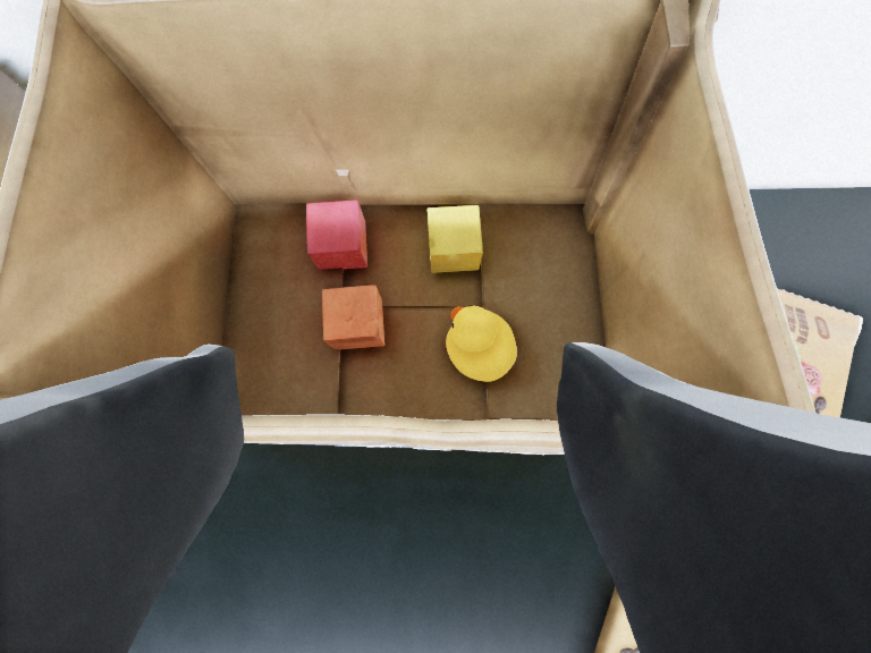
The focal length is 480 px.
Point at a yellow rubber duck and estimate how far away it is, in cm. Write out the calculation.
Location: (481, 354)
Opposite edges: (447, 337), (517, 350)
Size in the image = √((517 - 447)² + (350 - 337)²) = 71 px
Real size ≈ 4.7 cm
Depth = focal length · real size / size in the image = 480 · 4.7 / 71 = 31.8 cm
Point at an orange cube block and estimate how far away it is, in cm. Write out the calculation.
Location: (347, 321)
Opposite edges: (323, 319), (383, 315)
Size in the image = √((383 - 323)² + (319 - 315)²) = 60 px
Real size ≈ 4.0 cm
Depth = focal length · real size / size in the image = 480 · 4.0 / 60 = 32.0 cm
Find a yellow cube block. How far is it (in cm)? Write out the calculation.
Location: (463, 231)
Opposite edges: (453, 206), (457, 270)
Size in the image = √((457 - 453)² + (270 - 206)²) = 64 px
Real size ≈ 4.5 cm
Depth = focal length · real size / size in the image = 480 · 4.5 / 64 = 33.8 cm
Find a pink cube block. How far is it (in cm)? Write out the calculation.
Location: (330, 234)
Opposite edges: (334, 201), (338, 267)
Size in the image = √((338 - 334)² + (267 - 201)²) = 66 px
Real size ≈ 4.5 cm
Depth = focal length · real size / size in the image = 480 · 4.5 / 66 = 32.7 cm
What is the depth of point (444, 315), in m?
0.344
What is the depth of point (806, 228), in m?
0.361
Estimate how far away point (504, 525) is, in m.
0.317
